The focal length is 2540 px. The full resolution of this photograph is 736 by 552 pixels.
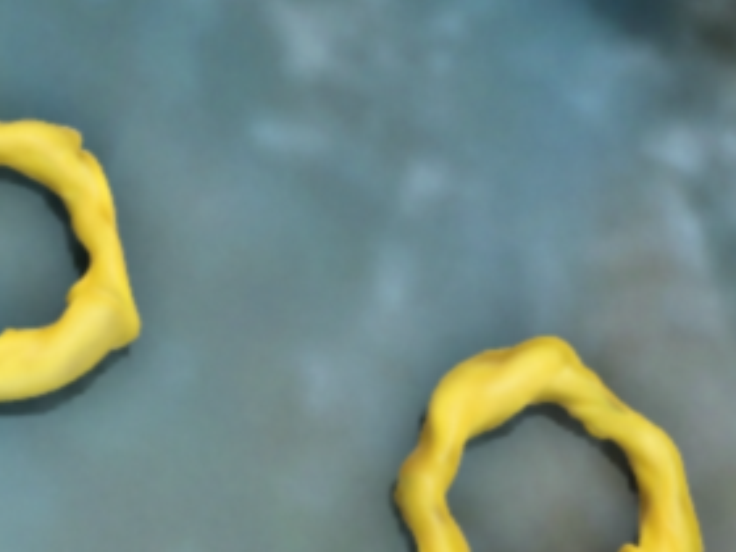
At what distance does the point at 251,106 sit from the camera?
48.7cm

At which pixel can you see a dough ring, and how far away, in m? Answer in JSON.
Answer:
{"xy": [419, 500], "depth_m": 0.450}

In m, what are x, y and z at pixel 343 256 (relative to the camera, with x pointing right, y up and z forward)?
(-0.005, 0.004, 0.478)

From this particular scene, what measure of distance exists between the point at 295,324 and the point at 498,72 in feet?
0.25

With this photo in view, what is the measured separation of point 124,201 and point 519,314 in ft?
0.26

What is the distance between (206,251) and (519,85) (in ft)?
0.26

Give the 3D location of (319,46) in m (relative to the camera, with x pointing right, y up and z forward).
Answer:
(-0.010, 0.045, 0.499)

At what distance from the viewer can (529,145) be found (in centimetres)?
50.3

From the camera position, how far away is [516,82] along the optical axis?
0.51m

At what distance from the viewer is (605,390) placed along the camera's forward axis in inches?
18.46

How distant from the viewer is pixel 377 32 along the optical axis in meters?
0.50

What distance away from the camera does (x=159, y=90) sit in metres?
0.48

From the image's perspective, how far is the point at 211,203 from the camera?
0.47m

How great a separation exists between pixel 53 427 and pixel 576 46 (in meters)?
0.14

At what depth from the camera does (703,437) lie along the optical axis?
48.5 cm
